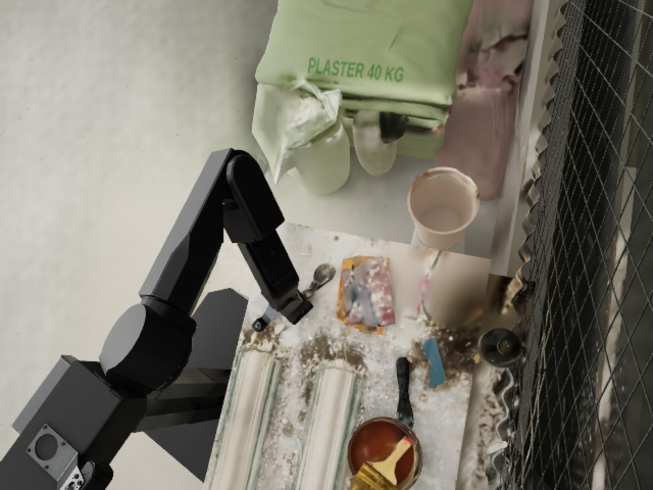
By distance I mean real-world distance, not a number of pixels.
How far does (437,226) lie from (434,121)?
382mm

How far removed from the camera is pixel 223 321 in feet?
6.64

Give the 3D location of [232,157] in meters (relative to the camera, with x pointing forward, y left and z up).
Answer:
(1.044, 0.182, 0.168)

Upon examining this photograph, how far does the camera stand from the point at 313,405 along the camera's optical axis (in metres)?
1.34

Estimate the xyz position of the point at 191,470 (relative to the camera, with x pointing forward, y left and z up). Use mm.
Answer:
(1912, 478, -796)

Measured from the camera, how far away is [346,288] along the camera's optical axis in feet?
4.59

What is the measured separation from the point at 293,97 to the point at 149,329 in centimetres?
128.1

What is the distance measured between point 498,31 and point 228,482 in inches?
77.95

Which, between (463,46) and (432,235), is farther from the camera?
(463,46)

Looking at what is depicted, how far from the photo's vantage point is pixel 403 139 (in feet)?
7.09

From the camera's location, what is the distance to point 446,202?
1905 millimetres

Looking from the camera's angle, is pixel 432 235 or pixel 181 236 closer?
pixel 181 236

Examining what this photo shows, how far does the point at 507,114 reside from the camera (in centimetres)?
215.6

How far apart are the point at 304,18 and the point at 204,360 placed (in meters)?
1.29

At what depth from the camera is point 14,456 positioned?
86.4 cm

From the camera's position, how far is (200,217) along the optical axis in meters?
0.98

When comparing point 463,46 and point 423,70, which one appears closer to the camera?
point 423,70
